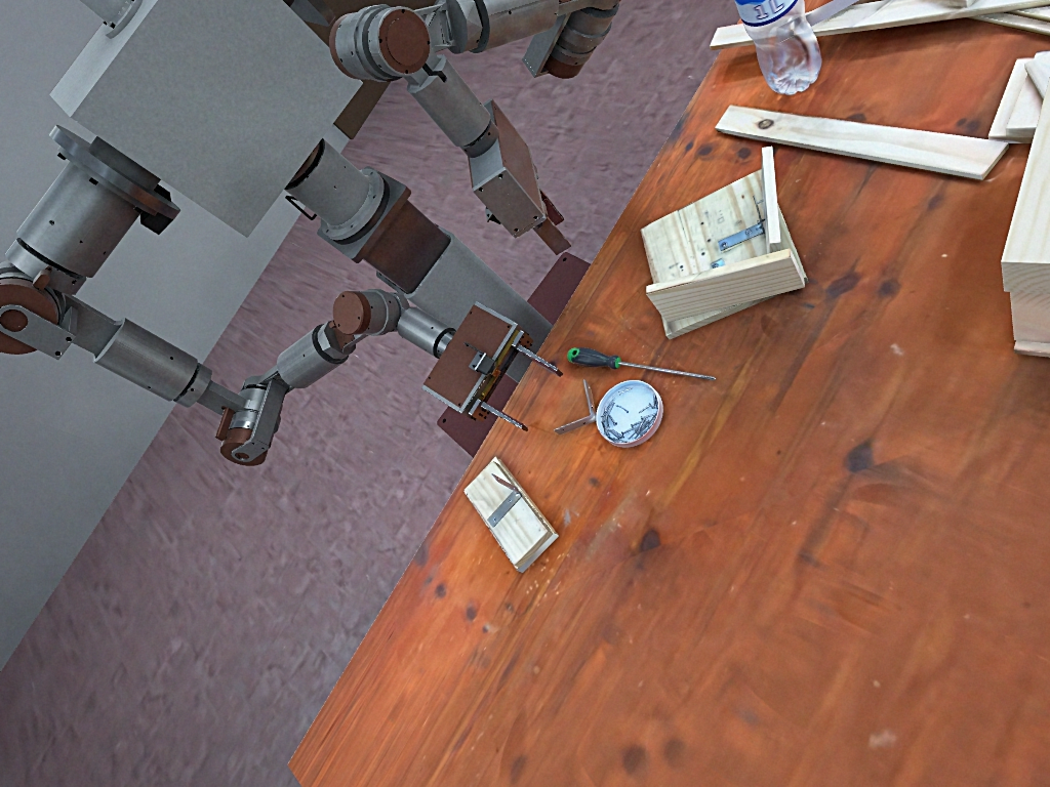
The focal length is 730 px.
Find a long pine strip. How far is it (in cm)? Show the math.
Position in the image: (873, 142)
Opposite edges: (718, 122), (997, 161)
Apparent span = √((997 - 718)² + (161 - 122)²) = 282 px
Actual span ≈ 39.3 cm
Distance from the camera = focal length · actual span / apparent span = 730 · 39.3 / 282 = 101.7 cm
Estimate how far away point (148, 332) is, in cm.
113.9
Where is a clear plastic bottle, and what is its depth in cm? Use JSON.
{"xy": [780, 43], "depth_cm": 100.9}
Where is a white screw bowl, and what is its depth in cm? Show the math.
Position in the image: (641, 391)
Opposite edges: (605, 438), (654, 389)
Apparent span = √((654 - 605)² + (438 - 389)²) = 69 px
Actual span ≈ 9.6 cm
Distance from the camera = focal length · actual span / apparent span = 730 · 9.6 / 69 = 101.6 cm
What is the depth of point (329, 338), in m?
1.161
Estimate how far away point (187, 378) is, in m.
1.159
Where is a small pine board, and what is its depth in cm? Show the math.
Position in the image: (516, 531)
Opposite edges: (489, 527), (526, 499)
Apparent span = √((526 - 489)² + (527 - 499)²) = 46 px
Actual span ≈ 6.7 cm
Distance from the camera = focal length · actual span / apparent span = 730 · 6.7 / 46 = 106.3 cm
